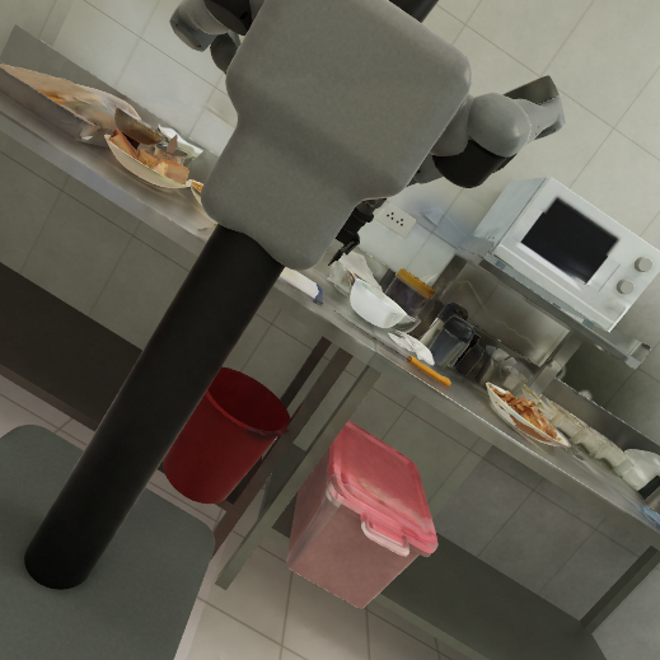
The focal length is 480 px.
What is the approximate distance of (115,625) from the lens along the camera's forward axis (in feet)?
2.99

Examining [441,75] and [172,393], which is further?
[172,393]

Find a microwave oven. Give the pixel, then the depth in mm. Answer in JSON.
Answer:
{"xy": [581, 279], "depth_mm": 1371}

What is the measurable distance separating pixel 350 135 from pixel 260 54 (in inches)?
6.31

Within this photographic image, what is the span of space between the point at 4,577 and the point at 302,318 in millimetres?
748

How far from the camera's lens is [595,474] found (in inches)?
57.40

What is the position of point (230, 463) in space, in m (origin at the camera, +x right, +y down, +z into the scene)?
(-0.256, 0.340, 1.257)

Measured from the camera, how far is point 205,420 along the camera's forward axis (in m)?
1.23

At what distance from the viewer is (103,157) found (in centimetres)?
126.9

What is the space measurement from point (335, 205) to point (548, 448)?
1.05m

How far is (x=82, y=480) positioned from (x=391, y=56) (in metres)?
0.83

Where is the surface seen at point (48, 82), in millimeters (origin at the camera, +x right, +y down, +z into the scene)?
(-790, -697, 1285)

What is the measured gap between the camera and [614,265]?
1.36 metres

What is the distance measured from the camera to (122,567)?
101.5 cm

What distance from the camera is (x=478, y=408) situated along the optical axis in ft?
4.27

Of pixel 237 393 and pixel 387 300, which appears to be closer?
pixel 237 393

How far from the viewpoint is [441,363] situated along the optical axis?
1487 mm

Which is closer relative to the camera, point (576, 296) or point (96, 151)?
point (96, 151)
